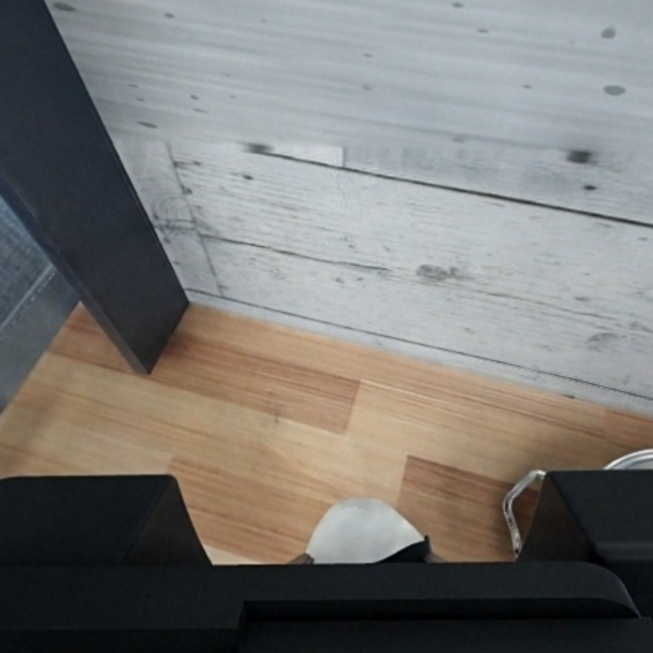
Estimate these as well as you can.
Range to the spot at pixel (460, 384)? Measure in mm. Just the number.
248

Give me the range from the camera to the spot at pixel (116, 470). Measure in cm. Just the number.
23.6

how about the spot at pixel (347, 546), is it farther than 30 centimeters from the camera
no

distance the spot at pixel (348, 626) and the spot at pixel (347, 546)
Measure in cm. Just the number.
10.2

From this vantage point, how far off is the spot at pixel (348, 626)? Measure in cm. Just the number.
3.6

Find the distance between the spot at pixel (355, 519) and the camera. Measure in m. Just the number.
0.137

